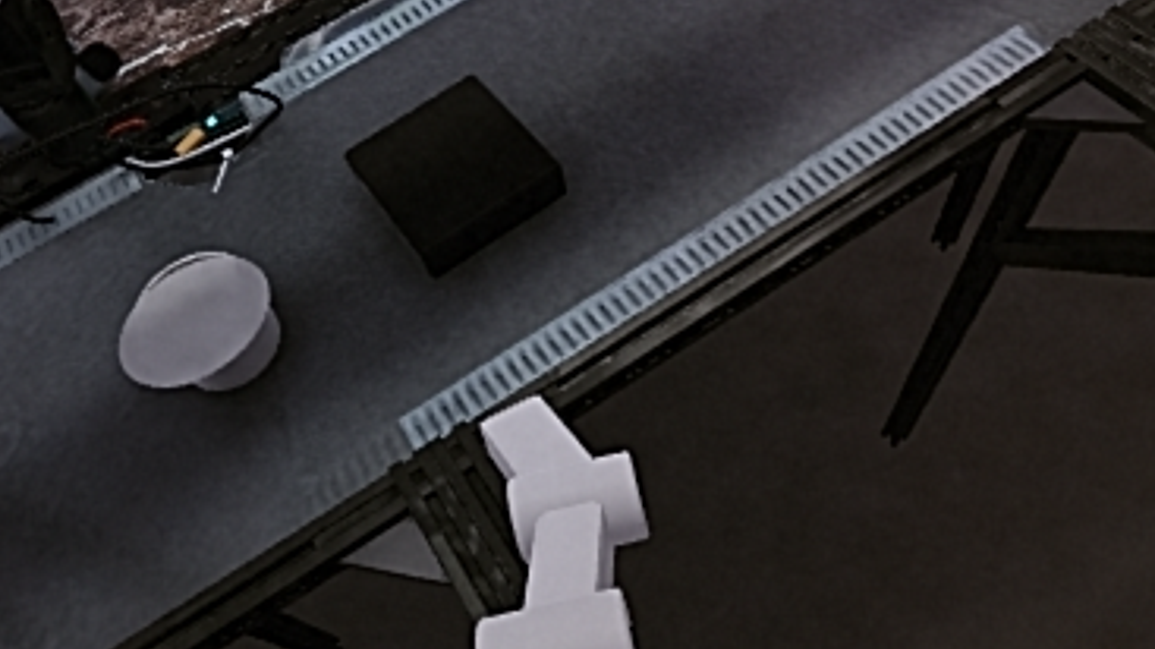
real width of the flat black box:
0.13 m
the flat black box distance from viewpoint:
0.64 m
